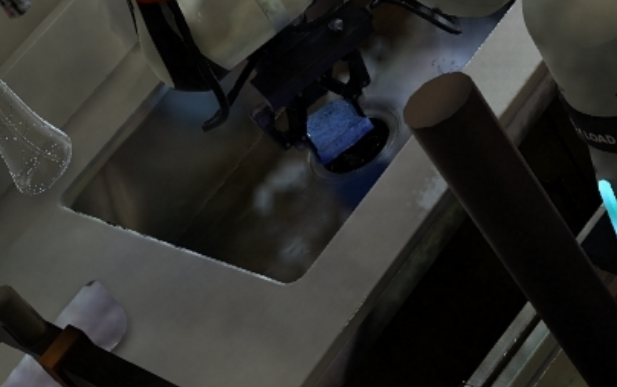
camera depth of the surface at (521, 185)	0.62m
the clear soap pump bottle seen at (16, 130) z distance from camera	1.56m
the surface at (344, 247) observed depth	1.27m
viewer distance to the surface at (584, 52)	0.98m
the surface at (542, 162) to the clear soap pump bottle seen at (16, 130) dist	0.58m
the surface at (544, 139) distance from the surface at (434, 52)	0.36m
